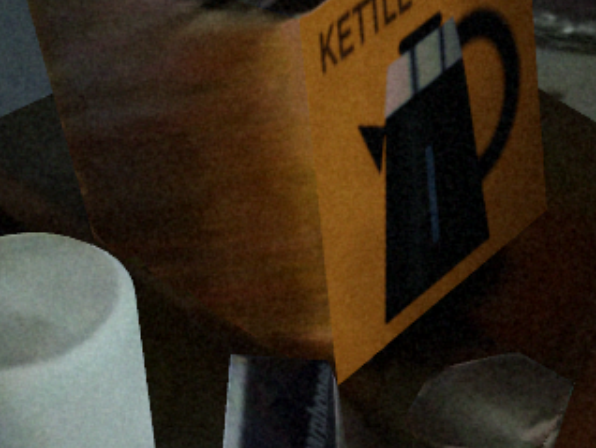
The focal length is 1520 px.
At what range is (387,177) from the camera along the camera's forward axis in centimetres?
67.5

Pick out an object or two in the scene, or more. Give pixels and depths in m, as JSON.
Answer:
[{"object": "small grey disc", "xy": [501, 437], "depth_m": 0.637}, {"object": "white canister", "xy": [47, 424], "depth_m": 0.563}]

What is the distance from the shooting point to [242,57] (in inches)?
24.50

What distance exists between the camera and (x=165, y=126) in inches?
26.74

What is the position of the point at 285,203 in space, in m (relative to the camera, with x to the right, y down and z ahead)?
(-0.005, -0.009, 0.652)

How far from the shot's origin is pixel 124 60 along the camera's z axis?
67.2cm

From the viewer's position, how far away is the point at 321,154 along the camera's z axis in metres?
0.63

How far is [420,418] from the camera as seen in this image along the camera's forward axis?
2.173 ft

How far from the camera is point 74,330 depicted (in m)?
0.56

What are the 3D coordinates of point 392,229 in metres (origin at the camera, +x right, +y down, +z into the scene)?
(0.043, 0.003, 0.690)

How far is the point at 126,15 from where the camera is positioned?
2.143ft

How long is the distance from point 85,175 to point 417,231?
0.17 metres
